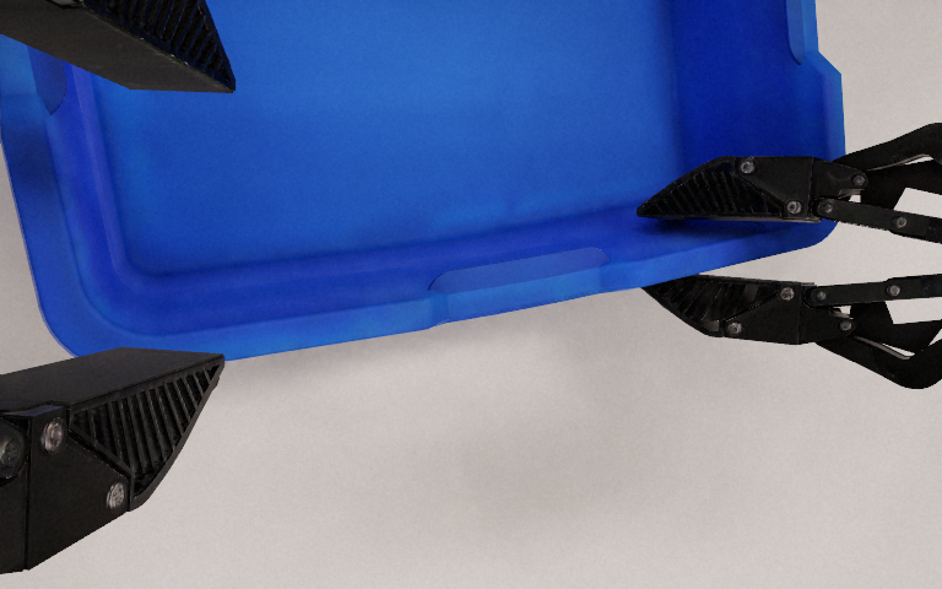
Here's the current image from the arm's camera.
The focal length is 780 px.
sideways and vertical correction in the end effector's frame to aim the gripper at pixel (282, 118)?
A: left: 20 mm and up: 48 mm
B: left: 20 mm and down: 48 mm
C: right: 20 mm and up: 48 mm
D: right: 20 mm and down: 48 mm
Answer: A
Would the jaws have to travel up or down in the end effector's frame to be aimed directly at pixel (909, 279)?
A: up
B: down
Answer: B
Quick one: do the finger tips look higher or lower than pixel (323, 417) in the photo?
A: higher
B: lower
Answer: A
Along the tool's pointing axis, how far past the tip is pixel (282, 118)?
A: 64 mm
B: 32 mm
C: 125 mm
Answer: C
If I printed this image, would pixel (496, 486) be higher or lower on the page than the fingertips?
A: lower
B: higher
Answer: A
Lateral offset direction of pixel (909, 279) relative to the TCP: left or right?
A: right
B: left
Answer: A
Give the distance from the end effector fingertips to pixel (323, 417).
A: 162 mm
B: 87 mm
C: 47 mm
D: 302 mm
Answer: A
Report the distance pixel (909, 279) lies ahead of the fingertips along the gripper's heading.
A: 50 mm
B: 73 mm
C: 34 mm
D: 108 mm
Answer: D
